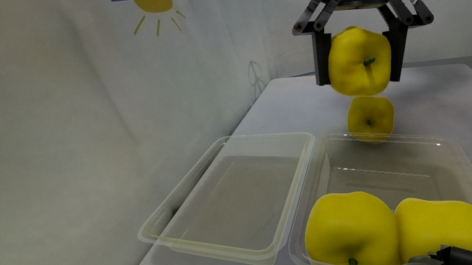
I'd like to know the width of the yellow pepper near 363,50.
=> 6.3 cm
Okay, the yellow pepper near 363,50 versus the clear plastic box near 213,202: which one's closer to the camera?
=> the yellow pepper
